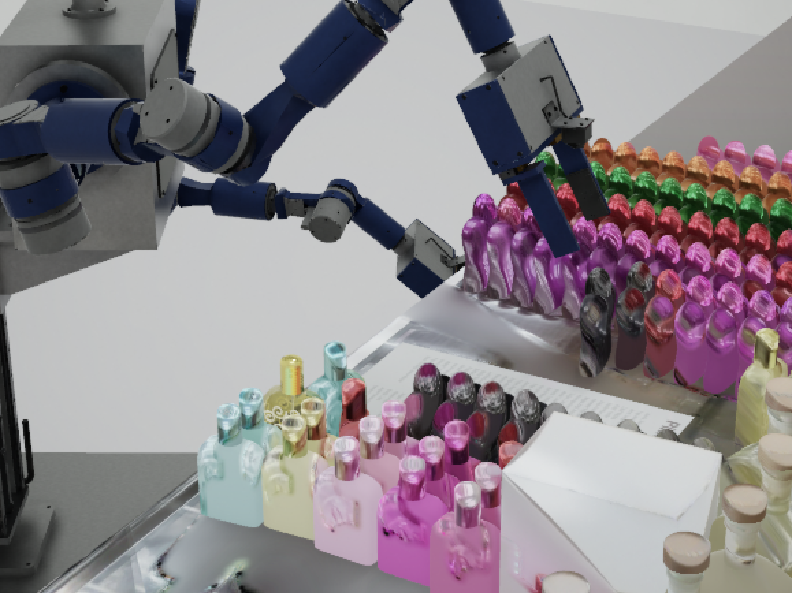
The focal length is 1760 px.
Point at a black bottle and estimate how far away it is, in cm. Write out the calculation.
Position in the image: (595, 306)
Edge pixels: (591, 376), (600, 276)
Span in pixels = √((600 − 591)² + (376 − 276)²) = 100 px
Real span ≈ 10.6 cm
Depth = focal length × real span ÷ span in pixels = 1760 × 10.6 ÷ 100 = 186.6 cm
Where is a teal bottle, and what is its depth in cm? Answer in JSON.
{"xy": [220, 459], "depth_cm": 155.5}
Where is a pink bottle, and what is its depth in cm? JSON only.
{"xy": [337, 506], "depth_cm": 150.5}
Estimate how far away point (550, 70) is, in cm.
170.4
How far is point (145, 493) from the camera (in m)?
2.66
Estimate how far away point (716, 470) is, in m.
1.38
